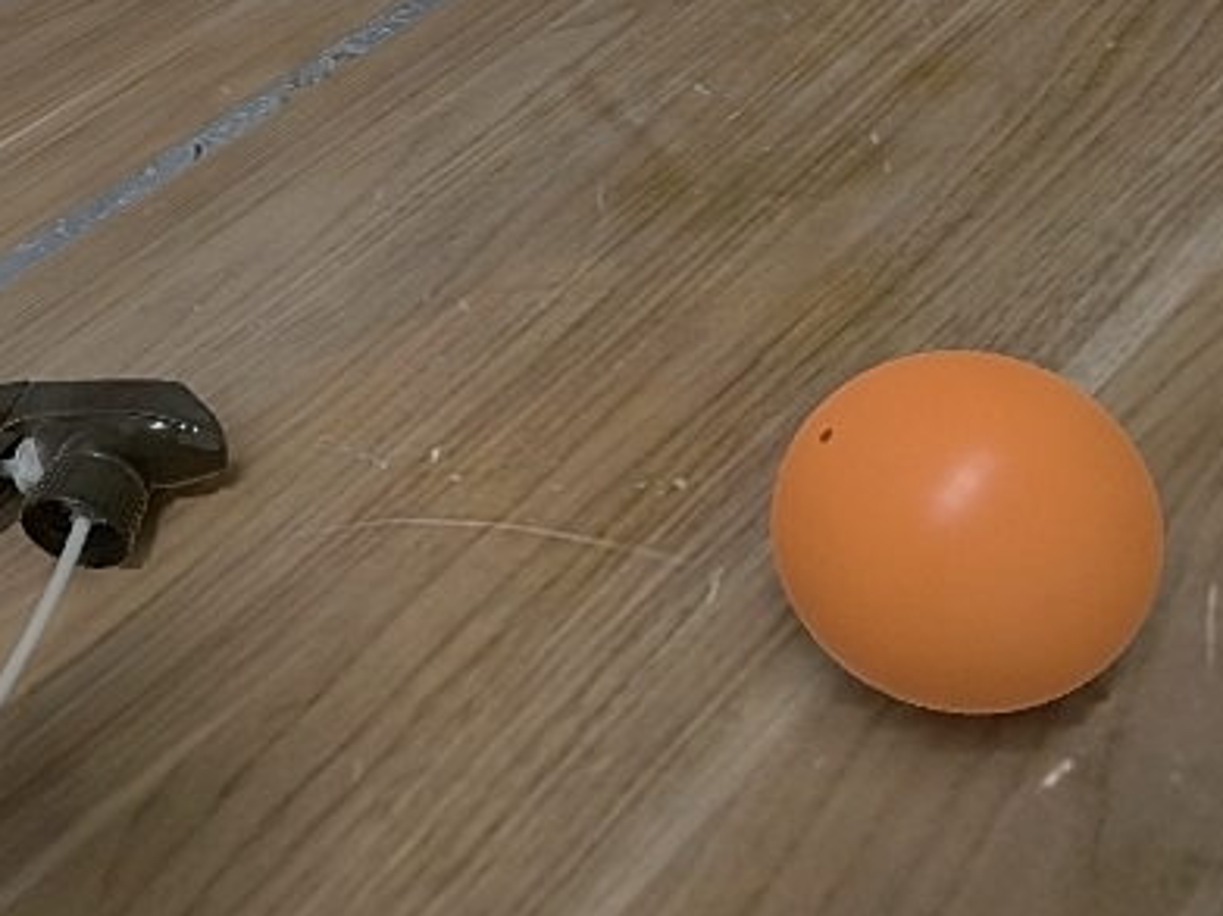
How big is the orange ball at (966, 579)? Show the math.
Real size: about 7.1 cm
Edges: (966, 350), (966, 712)
Apparent size = 712 - 350 = 362 px
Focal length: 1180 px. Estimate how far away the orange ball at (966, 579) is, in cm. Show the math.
Distance = focal length * real size / apparent size = 1180 * 7.1 / 362 = 23.1 cm
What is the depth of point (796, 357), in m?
0.347
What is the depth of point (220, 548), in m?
0.344
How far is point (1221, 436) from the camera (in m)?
0.296
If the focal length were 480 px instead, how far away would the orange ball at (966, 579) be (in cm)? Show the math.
Distance = focal length * real size / apparent size = 480 * 7.1 / 362 = 9.4 cm
